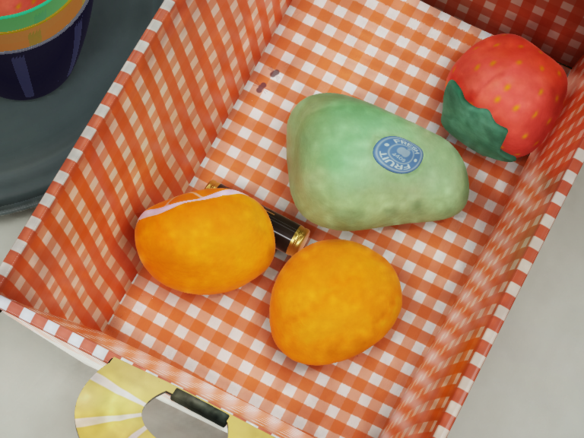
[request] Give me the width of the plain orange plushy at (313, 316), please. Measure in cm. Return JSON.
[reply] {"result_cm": 5.7}
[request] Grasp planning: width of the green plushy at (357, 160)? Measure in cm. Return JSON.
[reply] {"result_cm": 7.3}
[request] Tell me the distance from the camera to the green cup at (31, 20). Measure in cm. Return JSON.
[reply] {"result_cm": 68.0}
